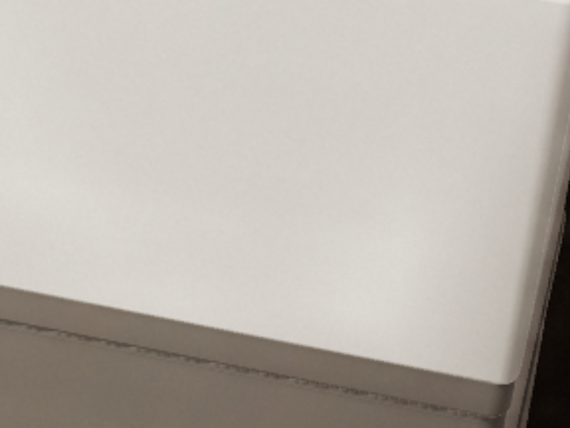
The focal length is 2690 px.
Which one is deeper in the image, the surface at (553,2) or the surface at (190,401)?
surface at (190,401)

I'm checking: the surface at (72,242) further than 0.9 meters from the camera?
Yep.

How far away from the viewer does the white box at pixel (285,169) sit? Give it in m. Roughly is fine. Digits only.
1.3

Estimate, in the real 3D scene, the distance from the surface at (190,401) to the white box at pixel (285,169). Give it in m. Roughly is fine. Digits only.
0.2

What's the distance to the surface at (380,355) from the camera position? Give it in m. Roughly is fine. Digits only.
1.4

